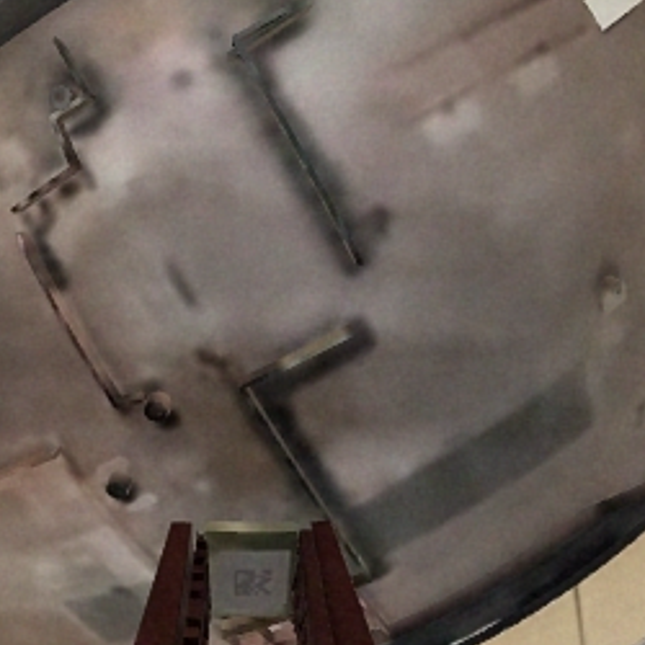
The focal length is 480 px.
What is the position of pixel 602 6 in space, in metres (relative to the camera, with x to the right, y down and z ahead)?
(0.078, -0.076, 0.091)

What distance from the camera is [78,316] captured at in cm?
9.2

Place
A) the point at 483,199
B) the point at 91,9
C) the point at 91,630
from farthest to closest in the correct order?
the point at 91,630
the point at 483,199
the point at 91,9

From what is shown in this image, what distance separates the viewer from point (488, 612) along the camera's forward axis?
133 mm

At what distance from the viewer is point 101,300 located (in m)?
0.092

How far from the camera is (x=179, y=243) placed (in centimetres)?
9.1

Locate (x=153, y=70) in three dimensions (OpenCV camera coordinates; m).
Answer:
(-0.033, -0.049, 0.080)

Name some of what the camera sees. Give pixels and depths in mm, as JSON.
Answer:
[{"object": "laptop bottom case", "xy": [303, 104], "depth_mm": 87}, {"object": "small rectangular block", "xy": [246, 566], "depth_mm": 81}]

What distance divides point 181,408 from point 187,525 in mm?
29

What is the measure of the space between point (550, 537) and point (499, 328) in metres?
0.080

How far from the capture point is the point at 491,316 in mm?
108

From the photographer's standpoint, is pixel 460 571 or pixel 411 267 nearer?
pixel 411 267

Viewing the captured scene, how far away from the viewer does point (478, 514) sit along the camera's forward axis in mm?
126

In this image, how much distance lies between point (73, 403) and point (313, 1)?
10.3 centimetres

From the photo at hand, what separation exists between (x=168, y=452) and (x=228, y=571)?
0.034m

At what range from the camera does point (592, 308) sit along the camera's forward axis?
11.3 centimetres

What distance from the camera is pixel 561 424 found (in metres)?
0.122

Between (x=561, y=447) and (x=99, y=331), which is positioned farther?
(x=561, y=447)
